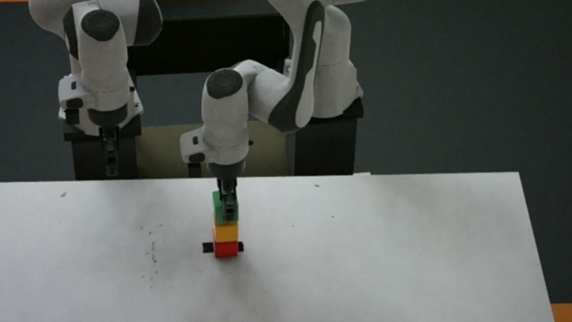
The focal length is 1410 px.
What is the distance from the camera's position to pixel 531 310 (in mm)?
2843

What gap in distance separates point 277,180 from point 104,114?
1.937 ft

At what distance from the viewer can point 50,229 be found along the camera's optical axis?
297.3cm

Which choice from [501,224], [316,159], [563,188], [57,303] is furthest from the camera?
[563,188]

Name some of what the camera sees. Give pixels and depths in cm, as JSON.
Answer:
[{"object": "red block", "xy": [227, 249], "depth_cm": 290.7}]

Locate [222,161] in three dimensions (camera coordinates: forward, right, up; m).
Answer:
(2.701, -0.123, -0.001)

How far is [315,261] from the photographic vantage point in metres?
2.925

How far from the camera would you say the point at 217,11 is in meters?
4.752

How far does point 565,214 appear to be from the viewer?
4.105 m

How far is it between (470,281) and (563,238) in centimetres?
121.5

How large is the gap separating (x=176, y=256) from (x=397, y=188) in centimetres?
51.6

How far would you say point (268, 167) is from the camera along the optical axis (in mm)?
3356

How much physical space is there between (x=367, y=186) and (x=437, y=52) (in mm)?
1624

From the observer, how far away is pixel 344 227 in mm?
2996

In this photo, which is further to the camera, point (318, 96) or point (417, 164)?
point (417, 164)

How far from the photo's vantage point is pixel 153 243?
2.951m

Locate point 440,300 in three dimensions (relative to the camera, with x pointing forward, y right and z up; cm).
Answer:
(285.6, 31.3, -28.2)
